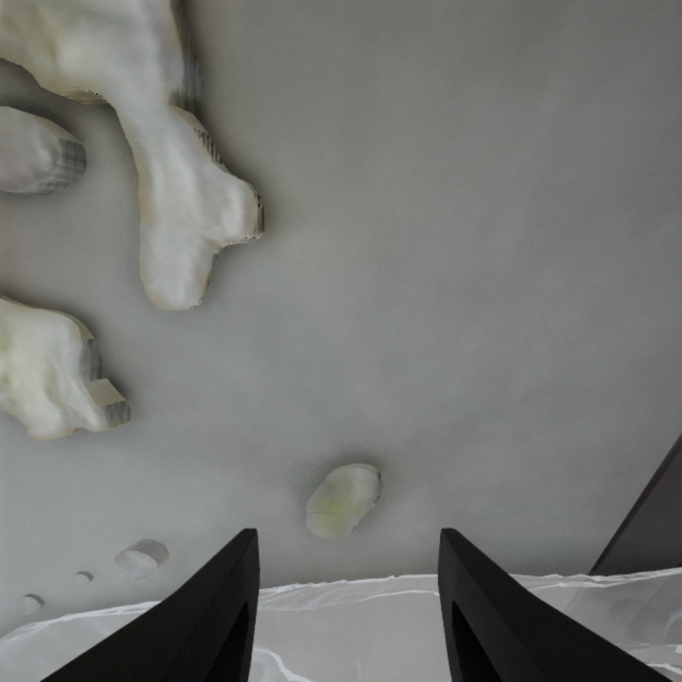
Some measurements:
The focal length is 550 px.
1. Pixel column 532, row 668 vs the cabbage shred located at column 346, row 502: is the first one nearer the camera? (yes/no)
Yes
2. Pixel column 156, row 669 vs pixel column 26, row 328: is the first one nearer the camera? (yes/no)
Yes
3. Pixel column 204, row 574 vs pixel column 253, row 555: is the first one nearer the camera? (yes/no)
Yes
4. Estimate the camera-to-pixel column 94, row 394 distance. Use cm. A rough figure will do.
11
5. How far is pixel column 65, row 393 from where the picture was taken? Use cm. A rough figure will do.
11
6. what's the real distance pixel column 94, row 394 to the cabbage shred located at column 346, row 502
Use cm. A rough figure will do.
6
